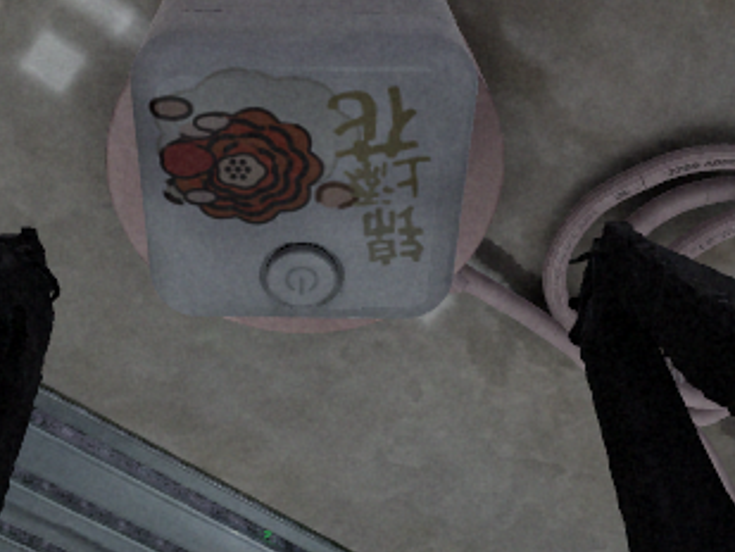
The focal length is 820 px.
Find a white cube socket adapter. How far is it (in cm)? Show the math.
Pixel: (374, 74)
Opposite edges: (136, 131), (470, 137)
Size in pixels = sqrt((470 - 136)**2 + (137 - 131)**2) = 334 px
Actual size ~ 5.6 cm
Distance from the camera = focal length * actual size / size in pixels = 820 * 5.6 / 334 = 13.7 cm
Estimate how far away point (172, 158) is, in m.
0.138
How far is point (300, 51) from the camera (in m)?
0.129
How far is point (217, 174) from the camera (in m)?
0.139
